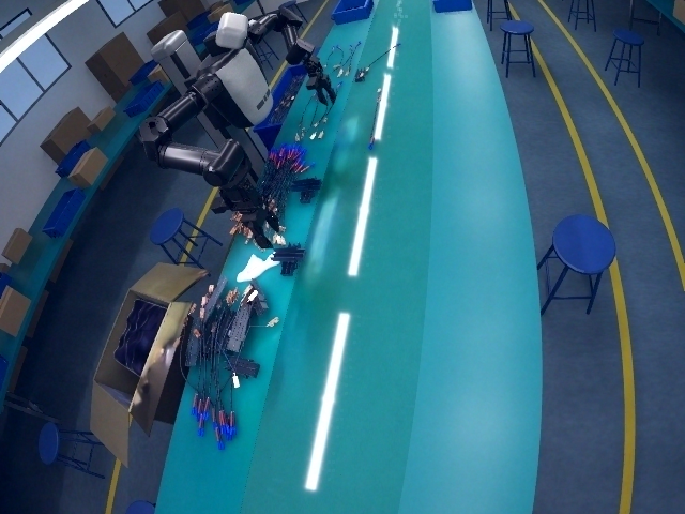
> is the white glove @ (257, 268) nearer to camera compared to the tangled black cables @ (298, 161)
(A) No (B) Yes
(B)
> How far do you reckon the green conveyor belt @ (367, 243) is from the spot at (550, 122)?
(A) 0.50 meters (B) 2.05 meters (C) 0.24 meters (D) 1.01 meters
(B)
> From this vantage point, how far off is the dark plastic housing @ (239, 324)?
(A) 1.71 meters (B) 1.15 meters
(B)
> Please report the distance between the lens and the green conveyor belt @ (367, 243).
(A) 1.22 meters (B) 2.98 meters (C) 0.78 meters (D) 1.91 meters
(A)
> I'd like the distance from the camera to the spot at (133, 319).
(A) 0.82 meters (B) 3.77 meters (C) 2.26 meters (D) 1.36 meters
(D)
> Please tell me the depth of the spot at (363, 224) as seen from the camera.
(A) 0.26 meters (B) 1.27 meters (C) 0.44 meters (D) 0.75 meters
(B)
